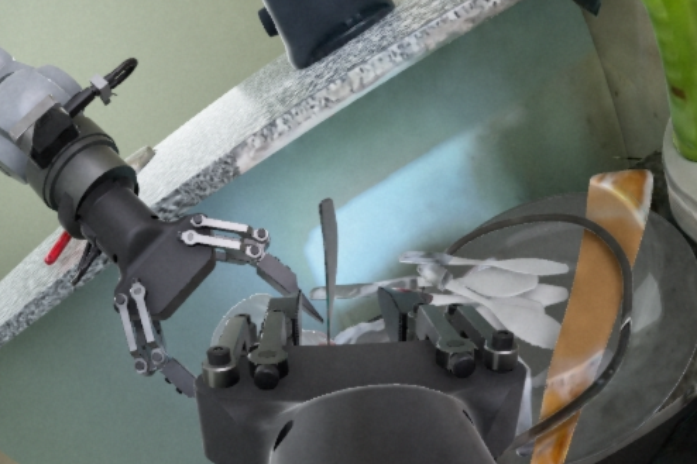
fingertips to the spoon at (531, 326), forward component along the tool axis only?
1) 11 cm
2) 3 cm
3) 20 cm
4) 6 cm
4
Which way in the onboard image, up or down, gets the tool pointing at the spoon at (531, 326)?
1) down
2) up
1
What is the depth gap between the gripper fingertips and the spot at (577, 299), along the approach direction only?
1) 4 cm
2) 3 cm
2
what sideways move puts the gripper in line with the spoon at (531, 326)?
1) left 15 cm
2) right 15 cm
2
